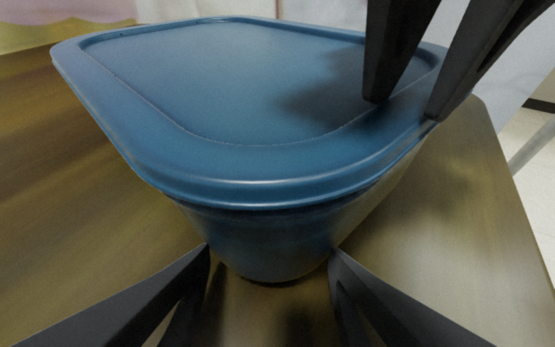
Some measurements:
Along the viewing direction, how far away is the blue lid near column 192, row 82?
4.4 inches.
Please compute the straight-line distance between the point at column 461, row 187 and the blue lid near column 192, row 82.
8.0 inches.
What's the straight distance from the point at column 64, row 303 over to the point at column 79, row 295?
0.2 inches.
Which object, the point at column 295, row 233 or the point at column 307, row 336, has more distance to the camera?
The point at column 307, row 336.
When you look at this photo, can you tell me which of the two, the point at column 79, row 295 or the point at column 374, row 118, is positioned farther away from the camera that took it?
The point at column 79, row 295.
